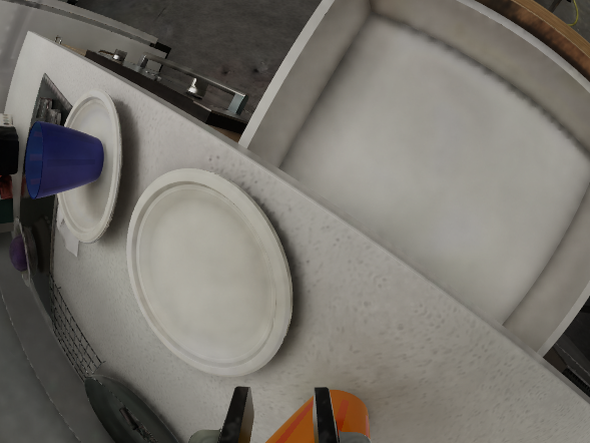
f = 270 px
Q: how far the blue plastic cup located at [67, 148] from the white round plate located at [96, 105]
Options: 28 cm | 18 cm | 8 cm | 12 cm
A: 8 cm
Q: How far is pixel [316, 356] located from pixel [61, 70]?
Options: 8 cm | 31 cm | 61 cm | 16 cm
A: 61 cm
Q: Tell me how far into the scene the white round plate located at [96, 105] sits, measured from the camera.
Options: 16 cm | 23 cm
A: 23 cm
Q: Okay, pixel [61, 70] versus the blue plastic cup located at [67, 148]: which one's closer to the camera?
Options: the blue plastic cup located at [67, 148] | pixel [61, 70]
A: the blue plastic cup located at [67, 148]
